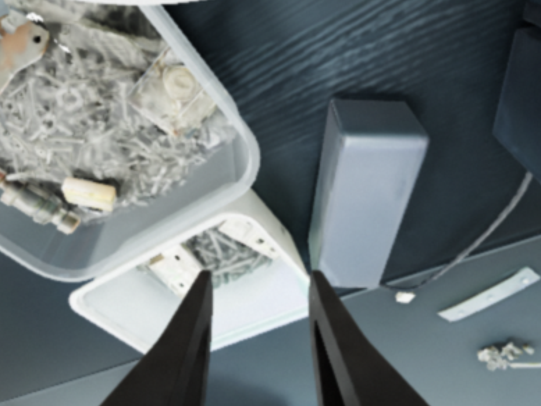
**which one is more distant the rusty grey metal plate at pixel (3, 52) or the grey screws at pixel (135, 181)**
The grey screws is further.

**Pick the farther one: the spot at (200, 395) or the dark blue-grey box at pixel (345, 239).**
That would be the dark blue-grey box at pixel (345, 239).

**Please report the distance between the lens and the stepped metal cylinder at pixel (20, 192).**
Around 24.7 centimeters.

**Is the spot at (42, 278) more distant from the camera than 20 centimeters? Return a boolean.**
true

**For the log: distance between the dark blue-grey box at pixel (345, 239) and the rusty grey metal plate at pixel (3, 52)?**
Around 22.7 centimeters, point to point.

